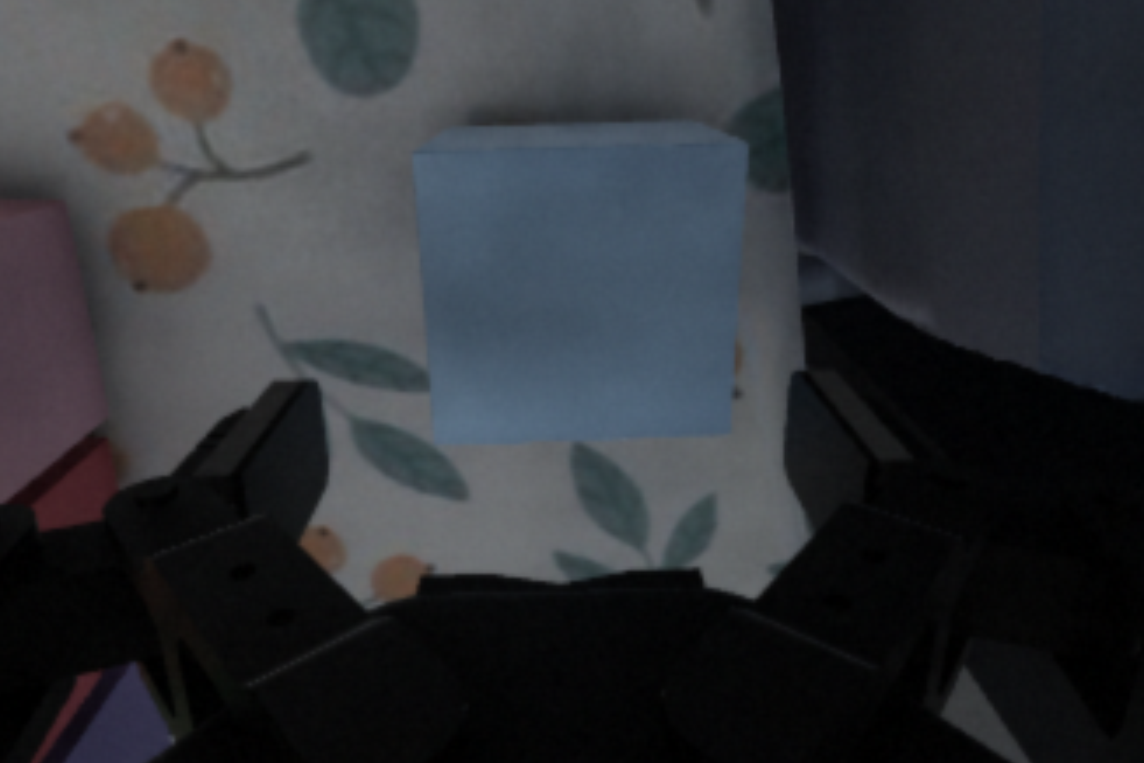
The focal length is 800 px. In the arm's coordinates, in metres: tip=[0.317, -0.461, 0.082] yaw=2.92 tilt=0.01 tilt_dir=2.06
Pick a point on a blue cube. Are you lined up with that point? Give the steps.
Blue cube: at (526, 337)
Where the gripper would land: (555, 352)
Gap right in the picture ~ -0.006 m
Gap up in the picture ~ 0.004 m
Picture right, in the arm's axes = (cos(yaw), sin(yaw)) = (cos(2.92), sin(2.92)) = (-0.976, 0.220)
Picture up, in the arm's axes = (-sin(yaw), cos(yaw)) = (-0.220, -0.976)
Move = gap right * picture right + gap up * picture up = -0.006 * (-0.976, 0.220) + 0.004 * (-0.220, -0.976) = (0.005, -0.005) m
New position = tip + move = (0.317, -0.461) + (0.005, -0.005) = (0.322, -0.466) m
Length of the move = sqrt(0.005**2 + (-0.005)**2) = 0.007 m
Lined up (within 0.02 m)? 0.007 < 0.02, so yes
